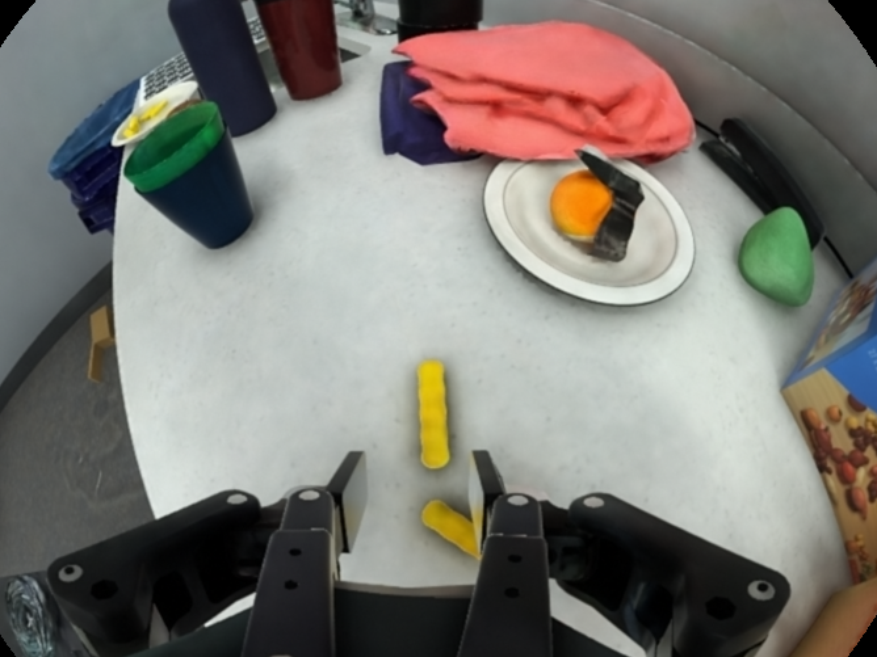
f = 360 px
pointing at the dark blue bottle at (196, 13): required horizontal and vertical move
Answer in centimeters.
20.8 centimeters left, 34.4 centimeters up.
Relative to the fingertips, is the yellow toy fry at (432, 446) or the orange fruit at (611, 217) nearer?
The yellow toy fry.
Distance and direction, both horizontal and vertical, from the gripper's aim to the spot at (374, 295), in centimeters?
3.0 centimeters left, 7.3 centimeters up.
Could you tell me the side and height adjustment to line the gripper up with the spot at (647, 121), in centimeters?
16.8 centimeters right, 21.2 centimeters up.
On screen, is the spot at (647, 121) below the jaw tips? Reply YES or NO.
NO.
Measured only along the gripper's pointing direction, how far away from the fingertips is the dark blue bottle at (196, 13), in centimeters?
Approx. 6.8 centimeters.
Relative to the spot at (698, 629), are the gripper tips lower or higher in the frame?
Higher.
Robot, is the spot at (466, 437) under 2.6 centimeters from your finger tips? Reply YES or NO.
NO.
